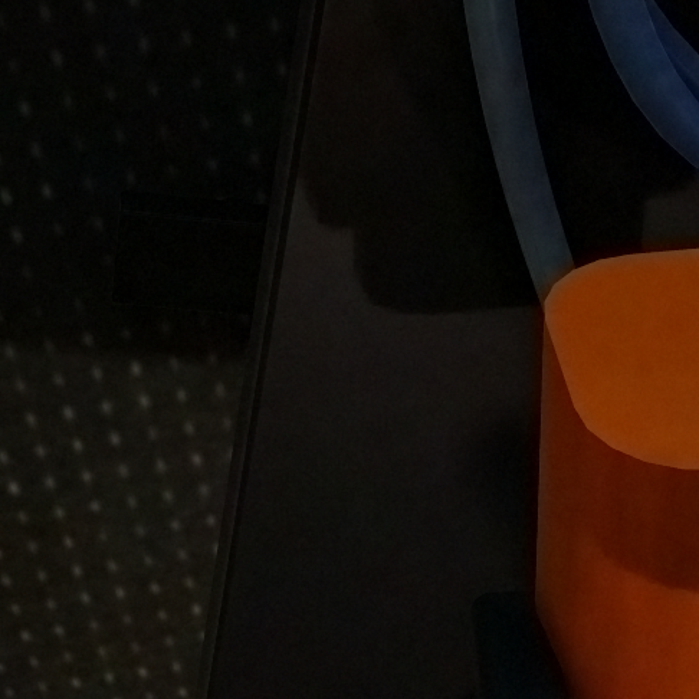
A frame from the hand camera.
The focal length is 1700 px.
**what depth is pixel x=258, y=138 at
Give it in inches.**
Approximately 40.3 inches

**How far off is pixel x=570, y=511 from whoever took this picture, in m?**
Approximately 0.134 metres

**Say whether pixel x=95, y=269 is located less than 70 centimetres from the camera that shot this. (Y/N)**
N

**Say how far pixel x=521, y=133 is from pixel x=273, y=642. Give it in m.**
Approximately 0.093 metres

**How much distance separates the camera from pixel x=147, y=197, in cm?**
Approximately 101.8 centimetres

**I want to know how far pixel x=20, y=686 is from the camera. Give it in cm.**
Approximately 125.7 centimetres

